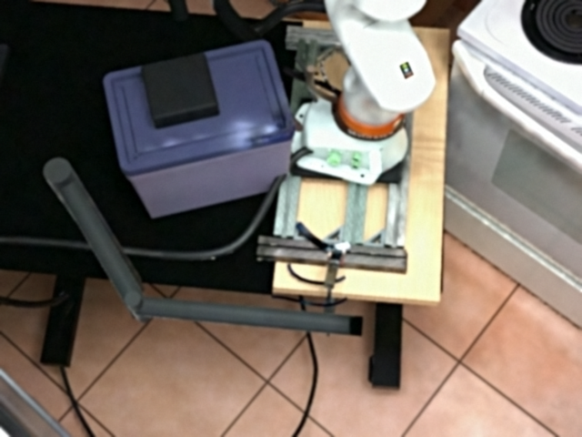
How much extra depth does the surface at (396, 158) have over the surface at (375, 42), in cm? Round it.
33 centimeters.

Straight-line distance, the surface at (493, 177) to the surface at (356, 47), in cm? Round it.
75 centimeters.

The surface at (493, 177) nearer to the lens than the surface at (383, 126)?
No.

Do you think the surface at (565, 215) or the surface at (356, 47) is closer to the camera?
The surface at (356, 47).

